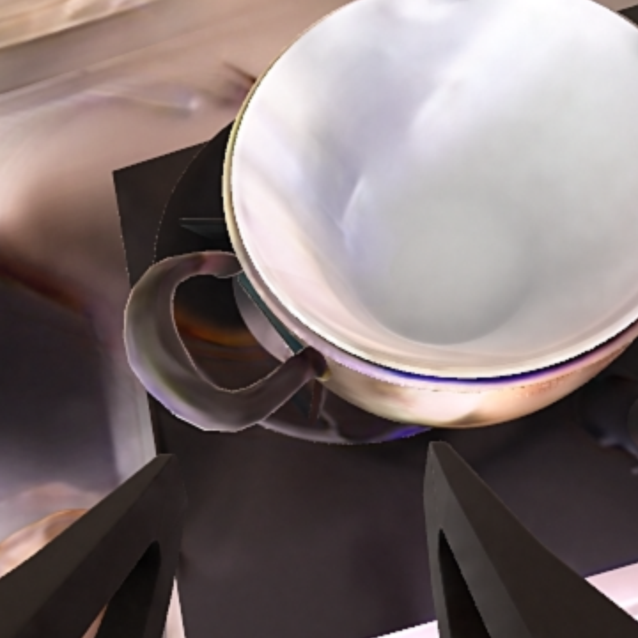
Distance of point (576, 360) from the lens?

0.160m

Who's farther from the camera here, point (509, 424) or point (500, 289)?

point (509, 424)

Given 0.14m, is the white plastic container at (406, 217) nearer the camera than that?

no

